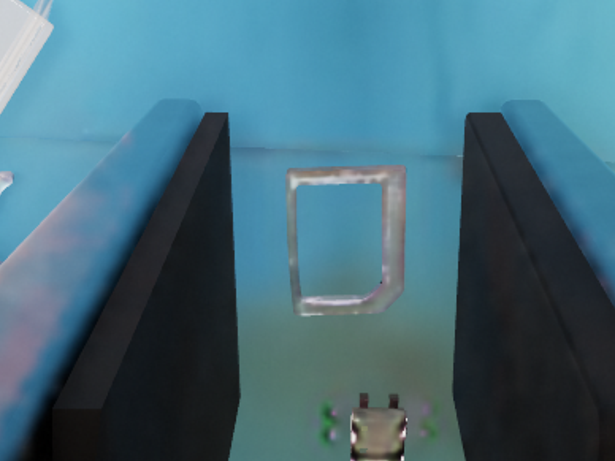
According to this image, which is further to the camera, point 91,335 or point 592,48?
point 592,48

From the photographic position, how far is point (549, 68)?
0.325 feet

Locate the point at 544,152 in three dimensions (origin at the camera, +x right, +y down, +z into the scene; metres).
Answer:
(0.017, -0.006, 0.073)

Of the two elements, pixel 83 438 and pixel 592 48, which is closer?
pixel 83 438

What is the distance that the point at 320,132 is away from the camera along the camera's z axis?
10.2cm

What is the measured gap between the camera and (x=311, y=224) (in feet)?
0.347

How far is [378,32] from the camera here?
0.098 m

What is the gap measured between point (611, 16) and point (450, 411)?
45 millimetres

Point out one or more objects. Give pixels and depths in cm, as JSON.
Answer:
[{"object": "loose silver connector", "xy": [378, 433], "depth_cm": 11.0}]

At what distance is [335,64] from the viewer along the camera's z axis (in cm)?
10.0

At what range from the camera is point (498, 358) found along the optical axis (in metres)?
0.069

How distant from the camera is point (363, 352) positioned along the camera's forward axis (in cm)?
11.1

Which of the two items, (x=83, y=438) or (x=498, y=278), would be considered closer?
(x=83, y=438)

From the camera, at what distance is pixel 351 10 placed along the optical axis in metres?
0.098

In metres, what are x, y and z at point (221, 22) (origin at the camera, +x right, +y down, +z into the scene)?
(-0.008, -0.020, 0.099)

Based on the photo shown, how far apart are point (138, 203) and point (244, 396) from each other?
0.053m
